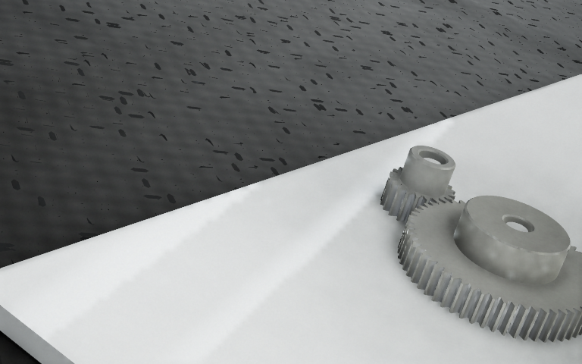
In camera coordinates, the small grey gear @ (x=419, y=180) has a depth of 378 millimeters.
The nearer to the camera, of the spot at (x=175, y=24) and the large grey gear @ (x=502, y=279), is the large grey gear @ (x=502, y=279).
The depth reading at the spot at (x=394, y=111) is 489 millimeters.
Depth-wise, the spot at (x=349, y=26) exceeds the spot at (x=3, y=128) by 197 millimeters.
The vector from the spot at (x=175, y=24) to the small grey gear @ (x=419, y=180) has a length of 166 millimeters.
